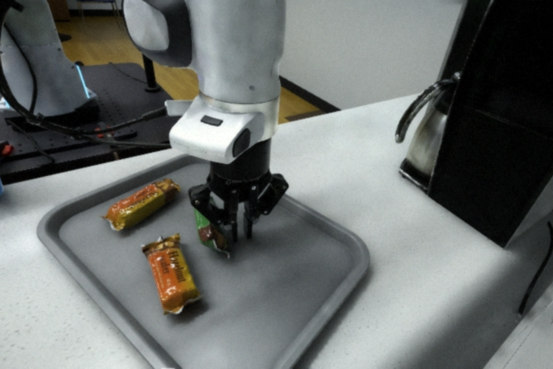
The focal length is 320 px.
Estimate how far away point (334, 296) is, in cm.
40.1
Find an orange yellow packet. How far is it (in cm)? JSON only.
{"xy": [160, 259], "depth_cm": 40.4}
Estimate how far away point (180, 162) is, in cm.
60.9
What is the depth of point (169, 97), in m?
0.957
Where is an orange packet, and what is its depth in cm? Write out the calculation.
Location: (153, 193)
Opposite edges: (110, 223), (175, 183)
Size in pixels = sqrt((175 - 110)^2 + (223 - 183)^2) = 76 px
Physical size: about 11.8 cm
Depth = focal length * physical size / size in pixels = 320 * 11.8 / 76 = 49.7 cm
